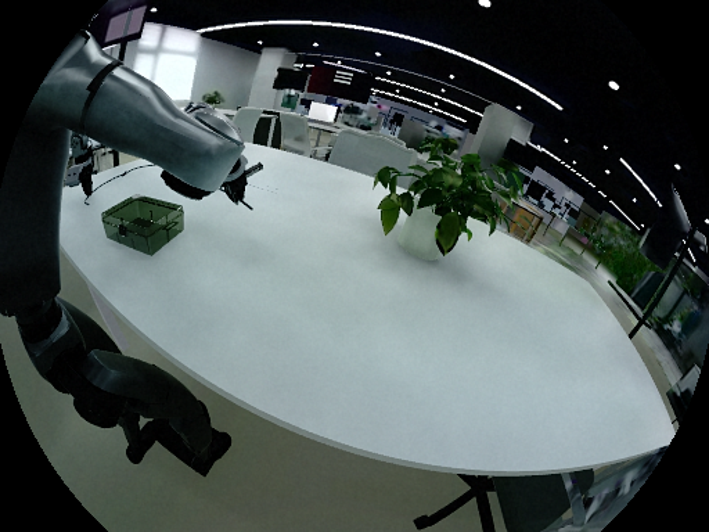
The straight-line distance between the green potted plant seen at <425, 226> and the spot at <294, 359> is 432mm.
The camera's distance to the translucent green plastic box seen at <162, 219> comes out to 355mm.
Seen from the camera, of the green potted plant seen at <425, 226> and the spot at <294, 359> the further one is the green potted plant seen at <425, 226>.
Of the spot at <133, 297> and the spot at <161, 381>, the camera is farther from the spot at <161, 381>.
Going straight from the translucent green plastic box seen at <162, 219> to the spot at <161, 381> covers 292mm.
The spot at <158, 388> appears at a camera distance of 302mm.
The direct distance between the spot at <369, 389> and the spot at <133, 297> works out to 372mm.
